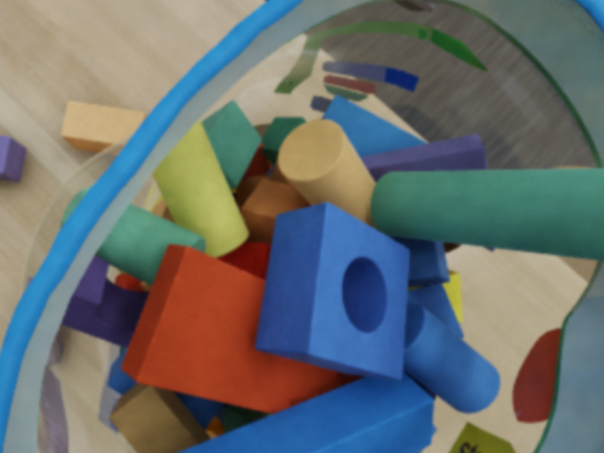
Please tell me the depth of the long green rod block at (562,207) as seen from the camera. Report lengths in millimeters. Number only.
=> 206
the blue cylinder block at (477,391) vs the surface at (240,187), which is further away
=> surface at (240,187)
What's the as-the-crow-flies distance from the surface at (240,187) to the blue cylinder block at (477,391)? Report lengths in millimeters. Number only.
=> 203
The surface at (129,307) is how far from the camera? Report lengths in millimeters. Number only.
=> 249
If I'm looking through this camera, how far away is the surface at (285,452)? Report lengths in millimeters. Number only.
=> 218
